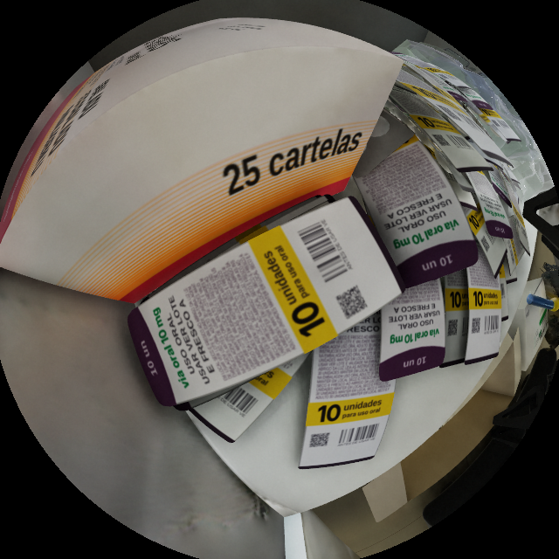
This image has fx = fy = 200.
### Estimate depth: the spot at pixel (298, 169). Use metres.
~0.062 m

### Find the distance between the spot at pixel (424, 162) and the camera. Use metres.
~0.061 m

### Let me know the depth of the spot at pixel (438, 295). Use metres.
~0.076 m

